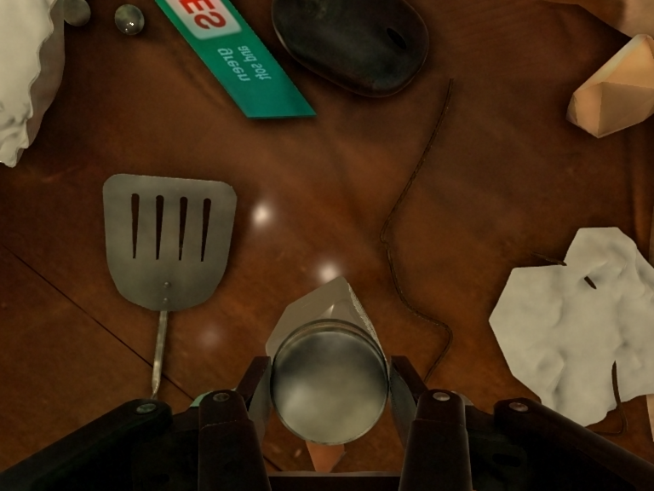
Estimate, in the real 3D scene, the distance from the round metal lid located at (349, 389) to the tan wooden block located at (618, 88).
21.7 cm
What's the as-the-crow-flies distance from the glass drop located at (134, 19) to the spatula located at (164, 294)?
16.6 cm
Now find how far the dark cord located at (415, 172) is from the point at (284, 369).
15.6 cm
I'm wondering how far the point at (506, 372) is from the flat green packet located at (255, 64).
24.9 cm
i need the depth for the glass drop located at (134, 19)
23.5 cm
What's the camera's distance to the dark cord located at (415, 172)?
24.6 cm
